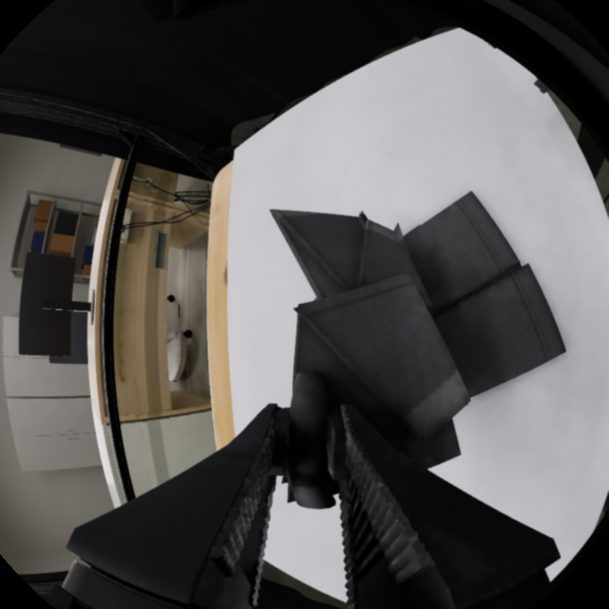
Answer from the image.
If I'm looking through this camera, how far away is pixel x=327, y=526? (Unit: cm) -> Estimated at 27.4 centimetres.
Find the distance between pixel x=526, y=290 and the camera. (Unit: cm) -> Close to 16.4 centimetres.
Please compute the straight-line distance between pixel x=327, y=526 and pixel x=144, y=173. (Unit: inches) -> Looks like 71.3 inches.
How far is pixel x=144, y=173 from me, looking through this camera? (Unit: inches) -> Roughly 51.9 inches.
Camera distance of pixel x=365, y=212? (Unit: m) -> About 0.277 metres from the camera.
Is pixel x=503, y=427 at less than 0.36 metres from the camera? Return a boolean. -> True
